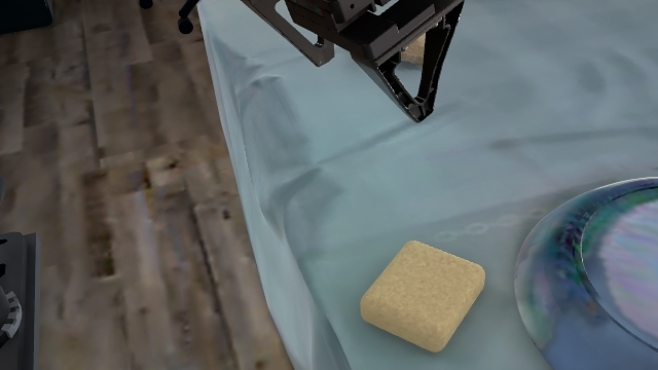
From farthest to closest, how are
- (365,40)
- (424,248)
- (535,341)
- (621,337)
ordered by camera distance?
(424,248) > (535,341) > (621,337) > (365,40)

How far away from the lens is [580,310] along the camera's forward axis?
1.448 feet

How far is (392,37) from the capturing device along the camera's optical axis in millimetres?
329

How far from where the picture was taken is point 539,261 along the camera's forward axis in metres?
0.489

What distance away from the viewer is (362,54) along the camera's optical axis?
0.328 m

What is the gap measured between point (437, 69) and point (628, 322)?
0.656 ft

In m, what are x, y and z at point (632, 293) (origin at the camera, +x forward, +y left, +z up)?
(0.446, -0.196, -0.070)

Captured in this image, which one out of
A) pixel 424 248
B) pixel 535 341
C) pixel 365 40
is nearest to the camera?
pixel 365 40

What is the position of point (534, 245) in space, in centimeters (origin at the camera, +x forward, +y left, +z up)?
(51.0, -15.1, -4.4)

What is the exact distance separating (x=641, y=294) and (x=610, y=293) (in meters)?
0.019

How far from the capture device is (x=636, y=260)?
469 mm

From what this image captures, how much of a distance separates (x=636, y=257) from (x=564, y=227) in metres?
0.052

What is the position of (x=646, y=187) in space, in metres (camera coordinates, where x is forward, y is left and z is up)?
(0.526, -0.241, -0.002)

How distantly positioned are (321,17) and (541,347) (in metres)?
0.262

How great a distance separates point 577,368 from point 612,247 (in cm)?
9.7

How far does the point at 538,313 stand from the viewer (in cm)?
46.3

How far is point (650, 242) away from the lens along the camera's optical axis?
482 mm

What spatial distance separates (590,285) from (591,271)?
0.014 m

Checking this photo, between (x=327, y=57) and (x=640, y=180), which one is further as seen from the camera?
(x=640, y=180)

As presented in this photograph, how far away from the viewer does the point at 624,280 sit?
45.6cm

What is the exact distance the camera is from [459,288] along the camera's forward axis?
1.548 ft

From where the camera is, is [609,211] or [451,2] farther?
[609,211]

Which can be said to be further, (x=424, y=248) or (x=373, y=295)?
(x=424, y=248)
